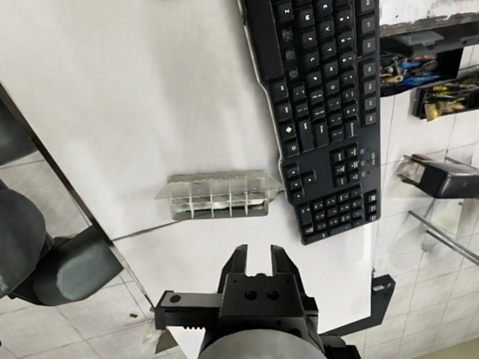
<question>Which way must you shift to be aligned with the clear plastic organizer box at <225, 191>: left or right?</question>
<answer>Left.</answer>
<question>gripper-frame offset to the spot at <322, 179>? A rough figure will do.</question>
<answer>Right by 9 centimetres, up by 3 centimetres, forward by 11 centimetres.</answer>
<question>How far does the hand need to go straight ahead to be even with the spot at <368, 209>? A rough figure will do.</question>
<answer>Roughly 13 centimetres.</answer>
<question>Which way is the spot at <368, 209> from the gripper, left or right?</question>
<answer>Right.</answer>
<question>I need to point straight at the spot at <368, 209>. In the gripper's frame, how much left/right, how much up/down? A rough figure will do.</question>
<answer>Right by 17 centimetres, down by 2 centimetres.</answer>
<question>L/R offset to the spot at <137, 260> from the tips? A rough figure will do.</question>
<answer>Left by 17 centimetres.</answer>
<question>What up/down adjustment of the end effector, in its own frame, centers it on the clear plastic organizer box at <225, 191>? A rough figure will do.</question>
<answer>Up by 4 centimetres.</answer>
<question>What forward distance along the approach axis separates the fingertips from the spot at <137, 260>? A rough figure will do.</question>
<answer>Roughly 11 centimetres.</answer>
